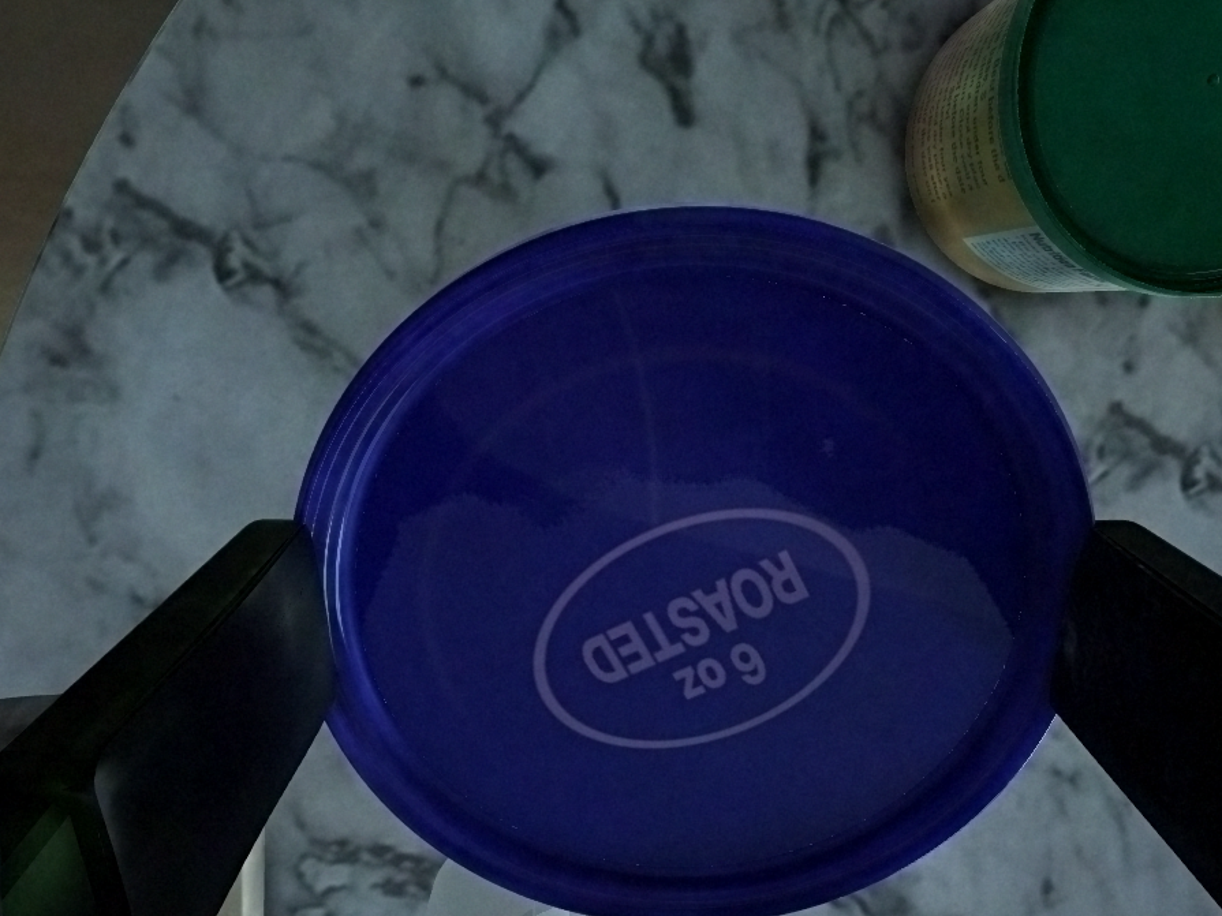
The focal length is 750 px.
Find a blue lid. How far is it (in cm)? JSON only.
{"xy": [776, 561], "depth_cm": 8.1}
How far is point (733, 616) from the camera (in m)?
0.083
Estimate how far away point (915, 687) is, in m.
0.086
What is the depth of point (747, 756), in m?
0.089
